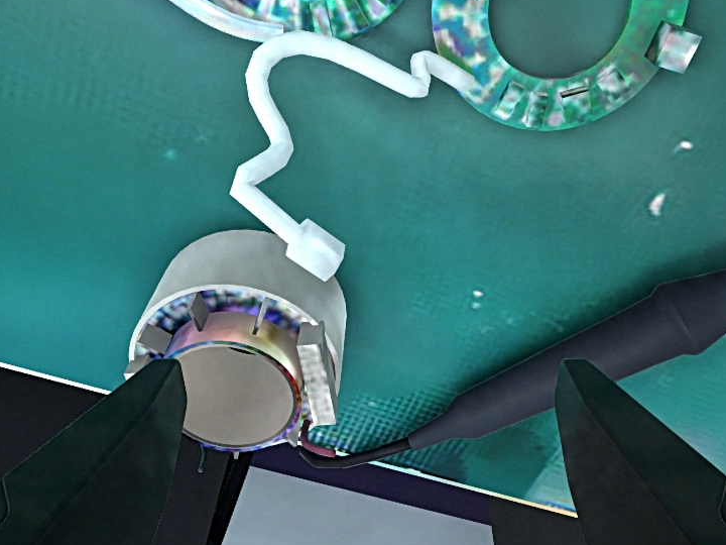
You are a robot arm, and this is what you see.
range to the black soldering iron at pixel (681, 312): 0.180 m
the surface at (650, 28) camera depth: 0.158 m
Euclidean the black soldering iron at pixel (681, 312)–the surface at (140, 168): 0.149 m
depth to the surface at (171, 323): 0.177 m
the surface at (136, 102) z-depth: 0.175 m
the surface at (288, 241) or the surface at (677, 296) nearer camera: The surface at (288, 241)
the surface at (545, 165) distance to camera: 0.179 m
